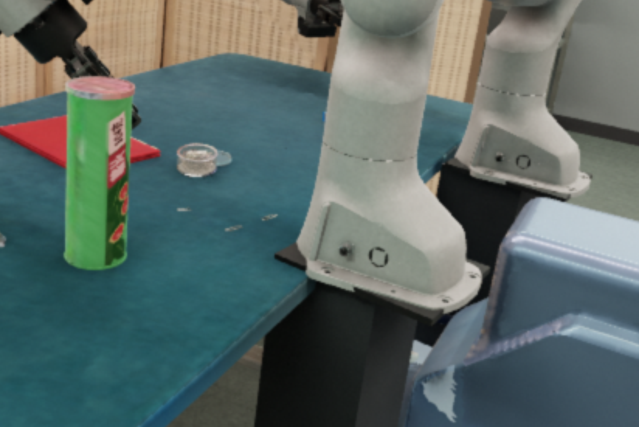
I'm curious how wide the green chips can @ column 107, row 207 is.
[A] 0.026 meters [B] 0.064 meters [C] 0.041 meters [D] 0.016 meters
[B]
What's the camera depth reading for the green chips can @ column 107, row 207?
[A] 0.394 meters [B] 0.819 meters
[B]
